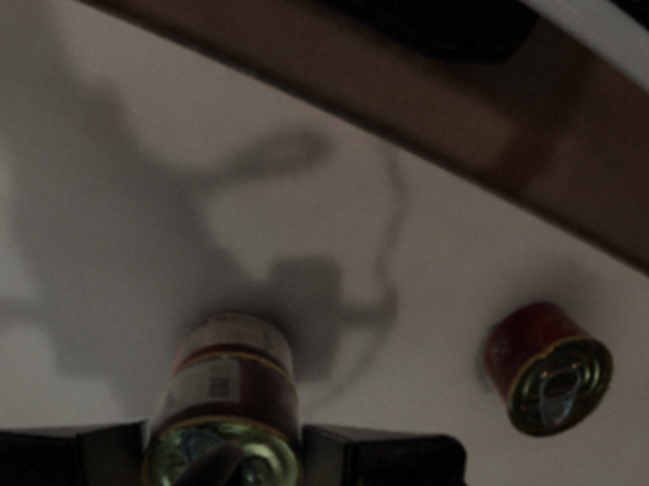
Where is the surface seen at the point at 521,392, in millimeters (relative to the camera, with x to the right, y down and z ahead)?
(89, 68, 247)

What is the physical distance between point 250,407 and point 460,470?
7.3cm

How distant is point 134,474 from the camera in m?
0.169

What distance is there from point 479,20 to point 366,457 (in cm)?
80.5

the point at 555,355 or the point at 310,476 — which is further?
the point at 555,355

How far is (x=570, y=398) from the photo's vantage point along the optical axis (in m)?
0.251

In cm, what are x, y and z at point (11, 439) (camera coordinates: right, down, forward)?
(-7.3, 4.9, 12.1)

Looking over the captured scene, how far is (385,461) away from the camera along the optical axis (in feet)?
0.436

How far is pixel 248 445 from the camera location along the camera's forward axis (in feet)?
0.583

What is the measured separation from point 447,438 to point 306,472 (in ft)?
0.203

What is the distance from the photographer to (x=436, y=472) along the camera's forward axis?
13.1 centimetres

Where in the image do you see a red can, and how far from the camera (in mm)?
(552, 394), 251 mm

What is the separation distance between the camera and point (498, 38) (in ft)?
2.691

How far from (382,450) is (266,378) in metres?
0.074

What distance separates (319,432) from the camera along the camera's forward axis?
16.2 cm

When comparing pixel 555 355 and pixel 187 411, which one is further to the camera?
pixel 555 355

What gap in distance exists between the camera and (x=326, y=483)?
15.4cm
